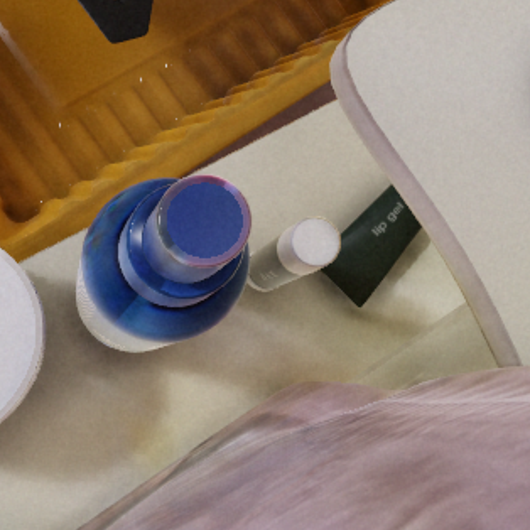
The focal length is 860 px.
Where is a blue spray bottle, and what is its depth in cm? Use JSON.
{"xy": [115, 259], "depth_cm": 19.9}
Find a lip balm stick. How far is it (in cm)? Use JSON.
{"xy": [264, 274], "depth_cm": 29.1}
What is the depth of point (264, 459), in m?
0.18
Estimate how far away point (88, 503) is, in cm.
28.5
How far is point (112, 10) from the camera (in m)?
0.31
